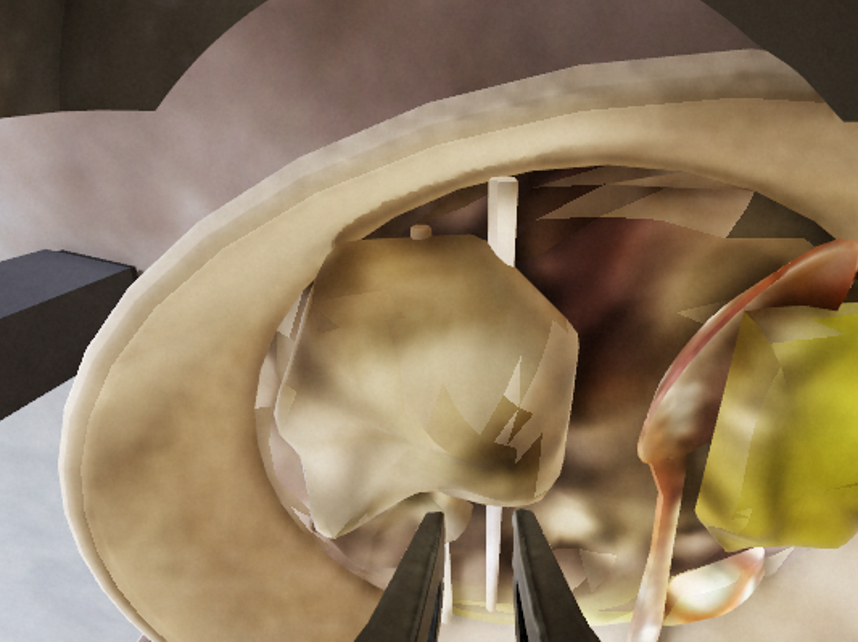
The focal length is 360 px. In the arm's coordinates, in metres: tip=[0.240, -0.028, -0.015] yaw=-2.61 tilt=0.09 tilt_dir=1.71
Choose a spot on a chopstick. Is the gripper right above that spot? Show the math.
Chopstick: pixel (503, 243)
Going straight down, the gripper lands at: (480, 469)
Gap right in the image ≈ 0.004 m
Gap up in the image ≈ 0.074 m
Image right, in the arm's axes = (cos(yaw), sin(yaw)) = (cos(-2.61), sin(-2.61)) = (-0.862, -0.507)
Image up, in the arm's axes = (-sin(yaw), cos(yaw)) = (0.507, -0.862)
Move = gap right × image right + gap up × image up = 0.004 × (-0.862, -0.507) + 0.074 × (0.507, -0.862) = (0.034, -0.066) m
Target = tip + move = (0.240, -0.028) + (0.034, -0.066) = (0.274, -0.094) m
Distance to move = √(0.034² + (-0.066)²) = 0.074 m
Lined up (within 0.02 m)? 0.074 ≥ 0.02, so no
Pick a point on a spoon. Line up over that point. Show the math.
Spoon: pixel (680, 388)
Going straight down, the gripper lands at: (480, 469)
Gap right in the image ≈ 0.049 m
Gap up in the image ≈ 0.037 m
Image right, in the arm's axes = (cos(yaw), sin(yaw)) = (cos(-2.61), sin(-2.61)) = (-0.862, -0.507)
Image up, in the arm's axes = (-sin(yaw), cos(yaw)) = (0.507, -0.862)
Move = gap right × image right + gap up × image up = 0.049 × (-0.862, -0.507) + 0.037 × (0.507, -0.862) = (-0.023, -0.057) m
Target = tip + move = (0.240, -0.028) + (-0.023, -0.057) = (0.217, -0.085) m
Distance to move = √((-0.023)² + (-0.057)²) = 0.061 m
Lined up before moving (within 0.02 m)? 0.061 ≥ 0.02, so no
